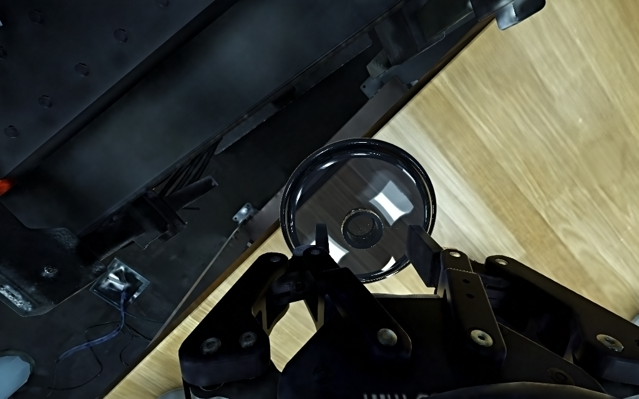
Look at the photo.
### What's the distance to pixel (131, 63) from the camera position?
(A) 7 cm
(B) 3 cm
(C) 12 cm
(D) 4 cm
(C)

### Estimate the camera's range to pixel (54, 182).
(A) 27 cm
(B) 49 cm
(C) 15 cm
(C)

### Which has the larger depth value, pixel (386, 343) or pixel (120, 220)?
(A) pixel (386, 343)
(B) pixel (120, 220)
(B)

### Find the distance between pixel (54, 182) and pixel (131, 63).
(A) 9 cm
(B) 18 cm
(A)

### How far from the camera would you say pixel (173, 254) is?
(A) 105 cm
(B) 203 cm
(A)

